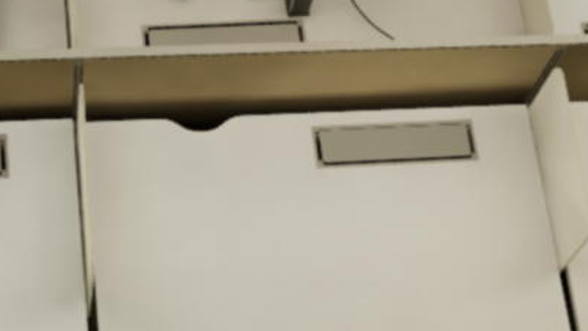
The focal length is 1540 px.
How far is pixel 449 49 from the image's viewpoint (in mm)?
4436

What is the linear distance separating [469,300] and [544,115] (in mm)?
625

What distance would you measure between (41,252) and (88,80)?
0.50 metres

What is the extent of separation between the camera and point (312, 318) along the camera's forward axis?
4.38 m

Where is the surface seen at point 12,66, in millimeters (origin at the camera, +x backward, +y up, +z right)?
(-4221, 269, -770)

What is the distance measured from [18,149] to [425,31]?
1.29m

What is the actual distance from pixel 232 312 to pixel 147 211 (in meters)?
0.39

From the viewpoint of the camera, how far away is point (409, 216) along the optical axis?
455.9 cm

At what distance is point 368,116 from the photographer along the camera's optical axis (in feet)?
15.35

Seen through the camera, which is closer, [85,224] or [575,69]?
[85,224]

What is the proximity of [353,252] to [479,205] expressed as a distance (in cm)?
42.4

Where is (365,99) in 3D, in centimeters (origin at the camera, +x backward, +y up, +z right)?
(-466.7, 20.0, 21.5)

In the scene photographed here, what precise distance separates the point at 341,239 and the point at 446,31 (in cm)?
75.0

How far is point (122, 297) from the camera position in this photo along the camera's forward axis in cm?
431.6

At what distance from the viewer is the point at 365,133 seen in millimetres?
4652

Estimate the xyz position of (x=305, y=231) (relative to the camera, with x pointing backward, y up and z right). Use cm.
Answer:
(-448.7, -19.2, 3.2)

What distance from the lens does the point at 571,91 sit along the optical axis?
15.727 ft

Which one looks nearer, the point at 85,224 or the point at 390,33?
the point at 85,224

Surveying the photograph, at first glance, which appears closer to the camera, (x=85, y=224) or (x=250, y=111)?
(x=85, y=224)

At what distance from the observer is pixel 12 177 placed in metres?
4.38

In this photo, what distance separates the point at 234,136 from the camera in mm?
4582
